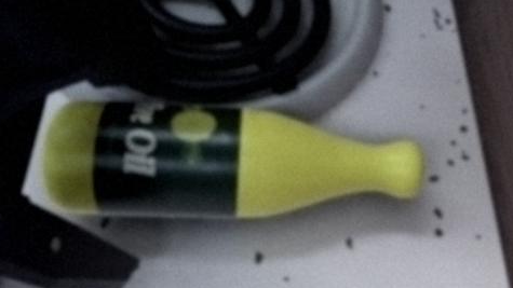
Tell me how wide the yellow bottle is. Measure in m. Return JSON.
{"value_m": 0.031}
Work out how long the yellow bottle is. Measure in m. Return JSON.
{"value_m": 0.105}
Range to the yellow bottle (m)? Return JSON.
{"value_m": 0.146}
